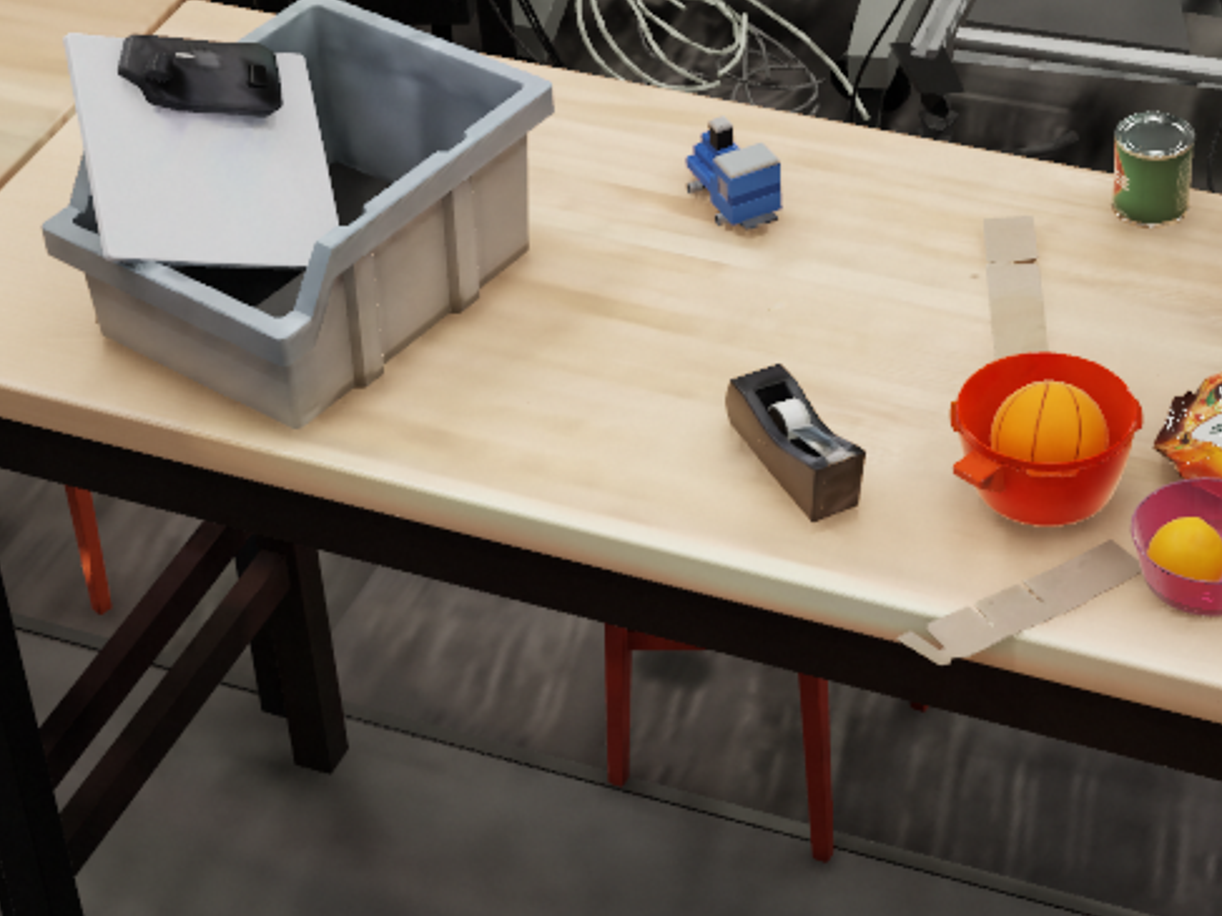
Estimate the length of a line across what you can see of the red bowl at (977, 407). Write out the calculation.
Real size ≈ 14.0 cm
Edge pixels: (956, 401), (1124, 469)
Size in pixels = √((1124 - 956)² + (469 - 401)²) = 181 px
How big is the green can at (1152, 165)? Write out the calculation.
Real size ≈ 10.0 cm
Edge pixels: (1150, 228), (1155, 112)
Size in pixels = √((1155 - 1150)² + (228 - 112)²) = 116 px
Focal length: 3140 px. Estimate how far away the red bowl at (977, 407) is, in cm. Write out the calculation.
Depth = focal length × real size / size in pixels = 3140 × 14.0 / 181 = 242.9 cm
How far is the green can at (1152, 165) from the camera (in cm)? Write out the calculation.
Depth = focal length × real size / size in pixels = 3140 × 10.0 / 116 = 270.7 cm
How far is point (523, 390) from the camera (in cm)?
258.3
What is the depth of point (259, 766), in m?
3.70
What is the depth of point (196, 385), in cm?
261.6
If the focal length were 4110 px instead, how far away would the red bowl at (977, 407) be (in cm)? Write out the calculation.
Depth = focal length × real size / size in pixels = 4110 × 14.0 / 181 = 317.9 cm
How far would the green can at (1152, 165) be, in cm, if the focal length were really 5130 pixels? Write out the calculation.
Depth = focal length × real size / size in pixels = 5130 × 10.0 / 116 = 442.2 cm
